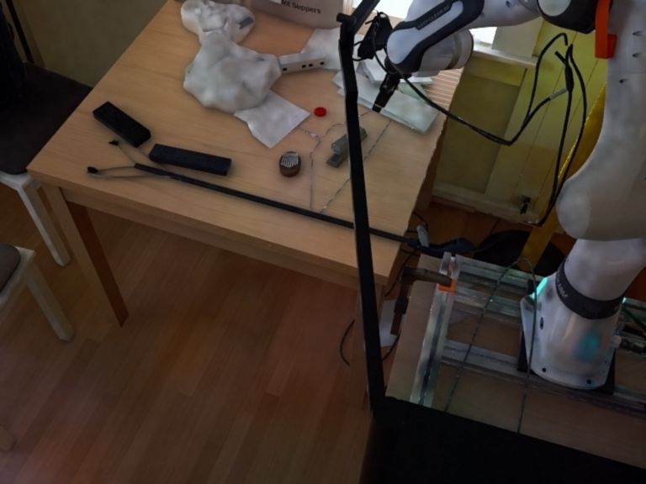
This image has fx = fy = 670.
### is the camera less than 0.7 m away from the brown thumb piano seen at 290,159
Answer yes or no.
no

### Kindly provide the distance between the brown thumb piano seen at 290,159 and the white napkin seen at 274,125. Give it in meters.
roughly 0.15 m

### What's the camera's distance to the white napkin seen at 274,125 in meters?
That's 1.69 m.

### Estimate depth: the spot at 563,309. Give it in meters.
It's 1.17 m away.

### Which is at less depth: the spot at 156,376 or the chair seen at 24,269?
It's the chair seen at 24,269.

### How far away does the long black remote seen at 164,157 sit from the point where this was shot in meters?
Approximately 1.58 m.

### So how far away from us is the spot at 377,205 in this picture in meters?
About 1.54 m.

